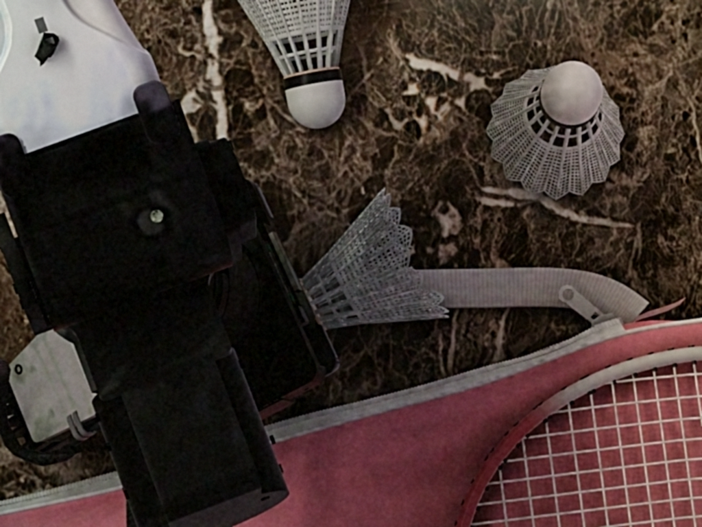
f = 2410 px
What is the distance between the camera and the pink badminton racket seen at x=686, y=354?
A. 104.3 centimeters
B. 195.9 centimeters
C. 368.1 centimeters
A. 104.3 centimeters
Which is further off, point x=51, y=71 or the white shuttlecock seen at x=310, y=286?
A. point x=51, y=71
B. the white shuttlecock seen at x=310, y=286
B. the white shuttlecock seen at x=310, y=286
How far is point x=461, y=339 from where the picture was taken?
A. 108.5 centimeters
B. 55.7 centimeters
A. 108.5 centimeters
